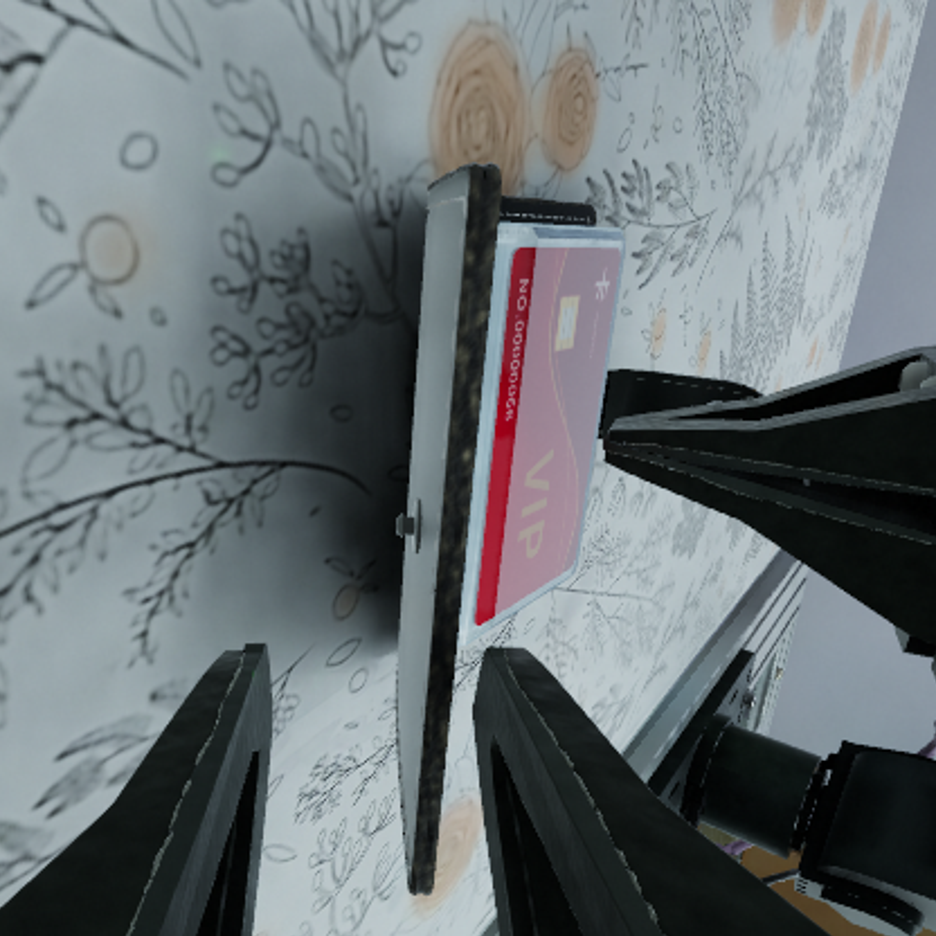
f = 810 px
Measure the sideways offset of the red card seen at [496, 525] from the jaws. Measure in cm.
Roughly 3.1 cm to the right for the red card seen at [496, 525].
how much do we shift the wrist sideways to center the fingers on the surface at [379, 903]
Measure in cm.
Something like 0.5 cm to the right.
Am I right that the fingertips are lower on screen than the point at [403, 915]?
No.
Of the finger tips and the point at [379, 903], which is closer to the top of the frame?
The finger tips are closer to the top edge than the point at [379, 903].
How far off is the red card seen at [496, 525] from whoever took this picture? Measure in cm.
Approximately 18.7 cm.
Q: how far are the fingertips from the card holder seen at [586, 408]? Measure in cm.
About 12.6 cm from the card holder.
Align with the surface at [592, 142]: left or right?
Right, I think.
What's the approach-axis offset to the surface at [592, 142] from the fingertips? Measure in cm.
Still 15.4 cm.
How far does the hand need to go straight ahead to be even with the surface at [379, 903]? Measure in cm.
Something like 3.7 cm.
